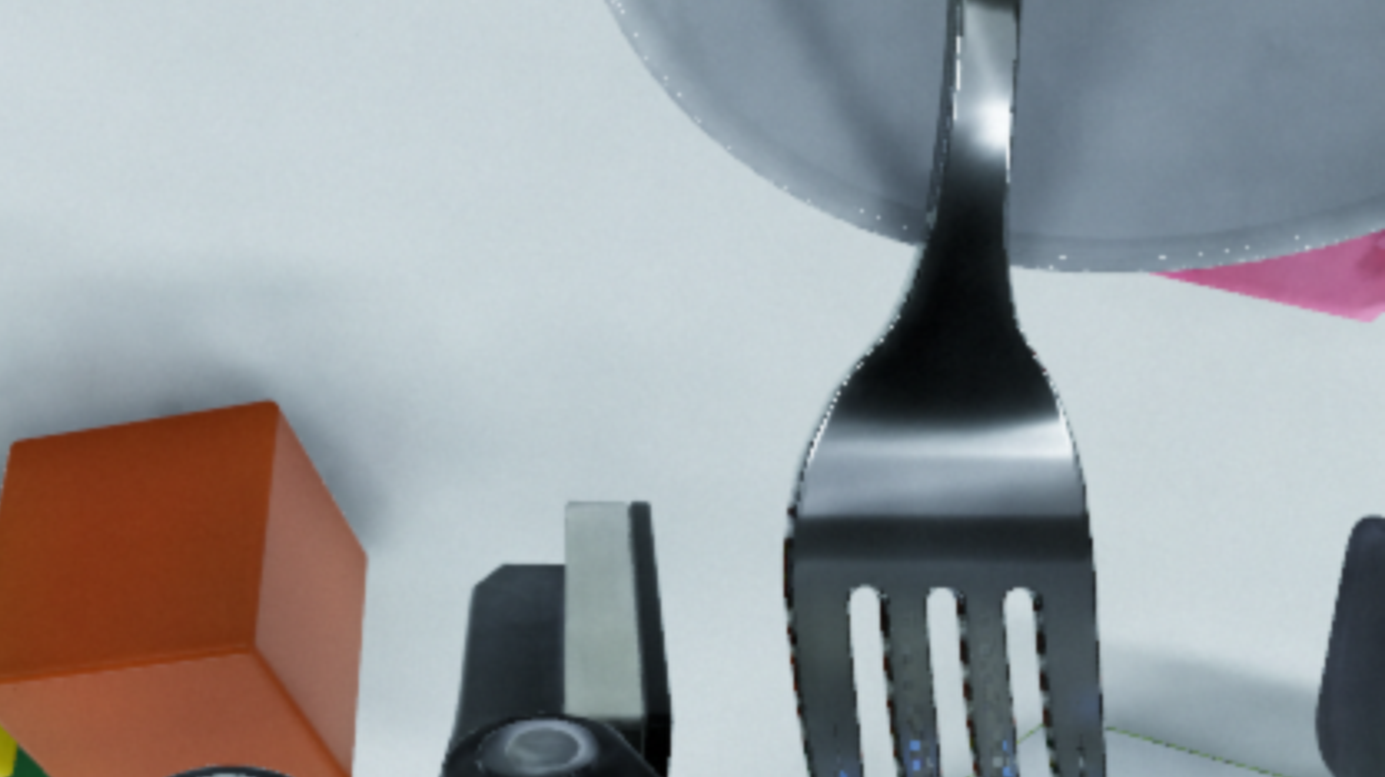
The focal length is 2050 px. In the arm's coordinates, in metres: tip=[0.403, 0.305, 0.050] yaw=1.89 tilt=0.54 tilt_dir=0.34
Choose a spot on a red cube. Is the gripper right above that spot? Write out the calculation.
Red cube: pixel (84, 609)
Where the gripper would land: above the image
Gap right in the image ≈ -0.108 m
Gap up in the image ≈ -0.136 m
Image right, in the arm's axes = (cos(yaw), sin(yaw)) = (cos(1.89), sin(1.89)) = (-0.314, 0.949)
Image up, in the arm's axes = (-sin(yaw), cos(yaw)) = (-0.949, -0.314)
Move = gap right × image right + gap up × image up = -0.108 × (-0.314, 0.949) + (-0.136) × (-0.949, -0.314) = (0.163, -0.060) m
Goal = tip + move = (0.403, 0.305) + (0.163, -0.060) = (0.566, 0.245) m
Distance to move = √(0.163² + (-0.060)²) = 0.174 m
Lined up (within 0.02 m)? 0.174 ≥ 0.02, so no
